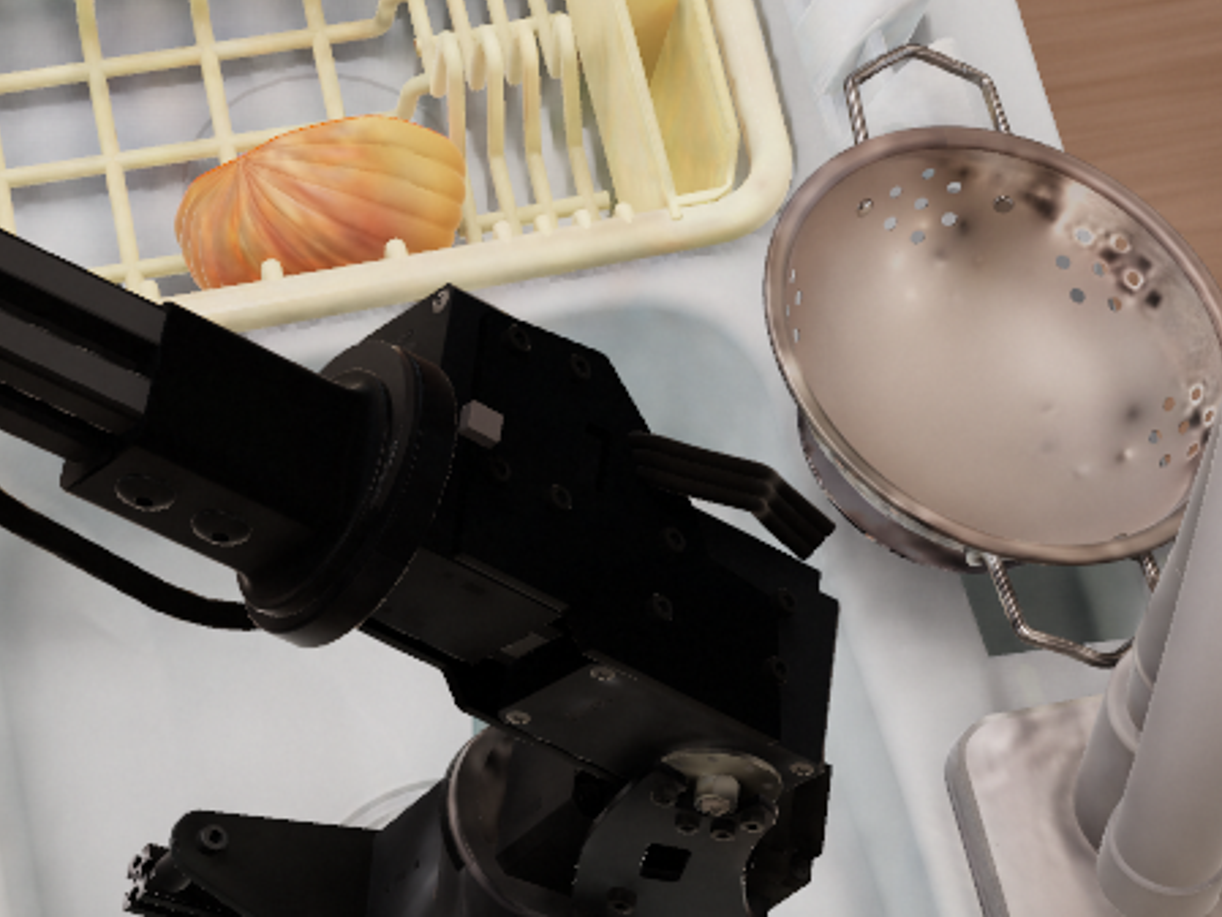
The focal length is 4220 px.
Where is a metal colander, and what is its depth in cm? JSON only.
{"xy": [959, 327], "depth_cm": 85.6}
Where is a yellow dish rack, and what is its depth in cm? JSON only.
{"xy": [657, 69], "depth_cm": 92.0}
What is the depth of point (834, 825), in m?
0.869
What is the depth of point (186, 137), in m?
0.939
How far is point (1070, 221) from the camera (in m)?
0.854
